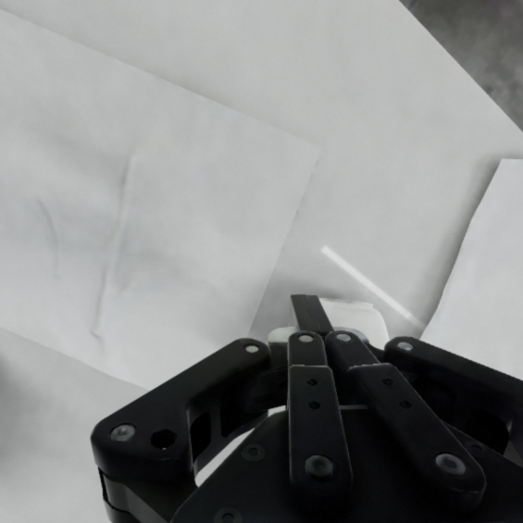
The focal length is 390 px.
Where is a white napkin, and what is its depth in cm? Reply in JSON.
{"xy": [197, 199], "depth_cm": 21.2}
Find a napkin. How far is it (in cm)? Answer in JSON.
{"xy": [517, 305], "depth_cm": 23.9}
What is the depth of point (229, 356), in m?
0.117
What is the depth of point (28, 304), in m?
0.238
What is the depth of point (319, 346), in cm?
12.2
